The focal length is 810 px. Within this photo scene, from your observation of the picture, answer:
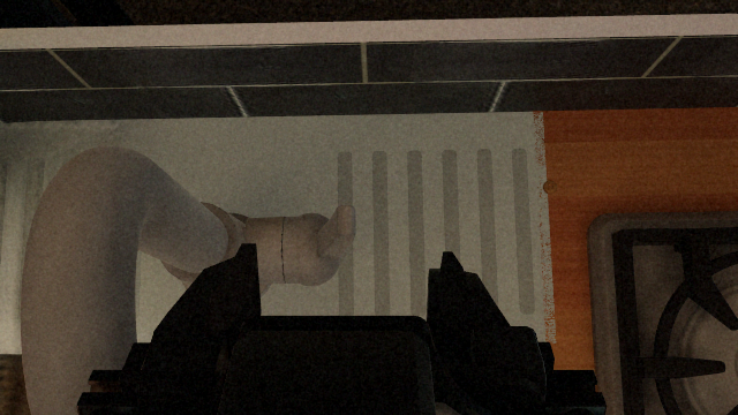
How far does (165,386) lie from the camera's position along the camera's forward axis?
0.475 feet

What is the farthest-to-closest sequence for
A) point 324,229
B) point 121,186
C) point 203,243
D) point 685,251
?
point 685,251 → point 324,229 → point 203,243 → point 121,186

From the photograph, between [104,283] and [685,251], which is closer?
[104,283]

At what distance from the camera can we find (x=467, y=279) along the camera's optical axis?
17.9 cm

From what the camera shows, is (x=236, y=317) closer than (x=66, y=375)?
Yes

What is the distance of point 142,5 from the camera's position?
1.008m

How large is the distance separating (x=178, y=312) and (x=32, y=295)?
0.046 meters

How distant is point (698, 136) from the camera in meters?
0.419

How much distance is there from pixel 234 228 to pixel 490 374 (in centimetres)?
21.9

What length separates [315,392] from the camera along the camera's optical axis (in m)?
0.105

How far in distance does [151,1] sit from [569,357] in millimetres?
787

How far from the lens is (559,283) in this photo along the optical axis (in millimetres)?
406

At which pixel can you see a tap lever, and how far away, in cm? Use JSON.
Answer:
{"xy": [311, 250], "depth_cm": 35.3}

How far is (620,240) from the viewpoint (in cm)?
38.8

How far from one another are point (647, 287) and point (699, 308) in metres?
0.026

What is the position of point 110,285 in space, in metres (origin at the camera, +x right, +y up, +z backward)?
(-0.061, -0.018, -0.191)

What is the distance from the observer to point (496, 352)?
0.479ft

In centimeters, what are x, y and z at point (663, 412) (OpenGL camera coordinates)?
(14.0, -9.7, -38.3)

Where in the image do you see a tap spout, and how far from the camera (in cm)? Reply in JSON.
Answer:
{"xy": [69, 216], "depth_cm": 19.4}
